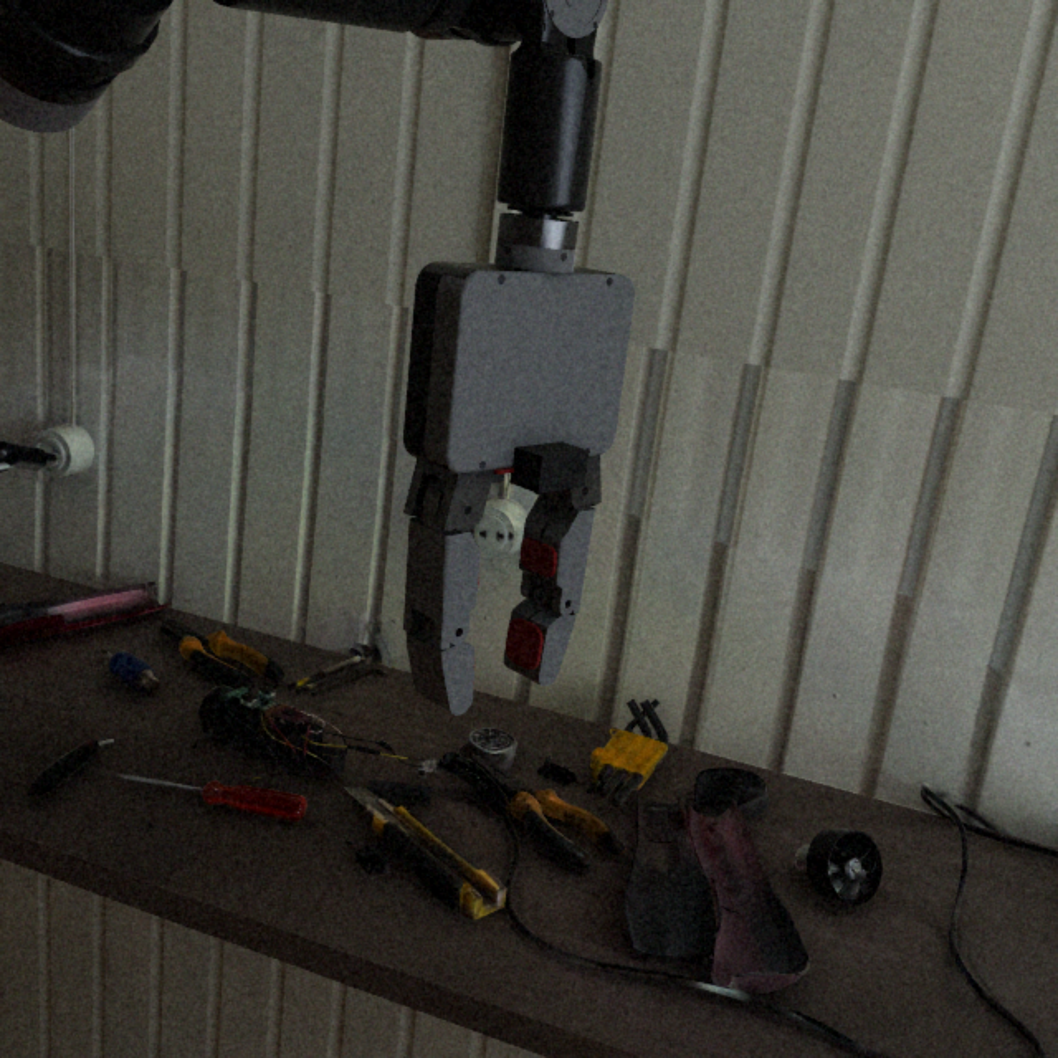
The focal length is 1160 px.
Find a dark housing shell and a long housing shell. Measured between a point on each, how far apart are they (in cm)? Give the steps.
Dark housing shell: pixel (663, 929), depth ≈ 80.8 cm
Long housing shell: pixel (757, 943), depth ≈ 80.6 cm
Gap across the image ≈ 6.6 cm
Depth gap = 80.8 - 80.6 = 0.2 cm
Straight-line distance = sqrt(gap across the image^2 + depth gap^2) = sqrt(6.6^2 + 0.2^2) = 6.6 cm
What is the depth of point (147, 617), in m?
1.22
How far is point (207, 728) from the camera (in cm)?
97.2
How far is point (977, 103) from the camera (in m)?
0.87
